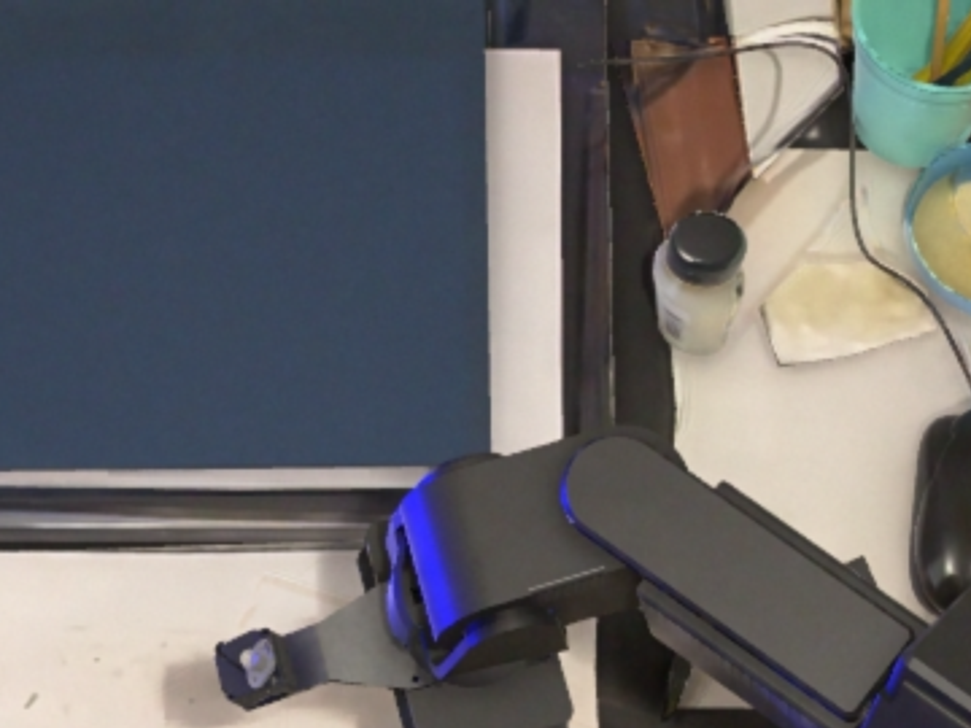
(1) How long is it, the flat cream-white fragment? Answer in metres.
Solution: Approximately 0.07 meters
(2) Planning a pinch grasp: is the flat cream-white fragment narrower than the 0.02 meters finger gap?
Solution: Nope
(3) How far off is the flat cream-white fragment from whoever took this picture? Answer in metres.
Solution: Approximately 1.88 meters
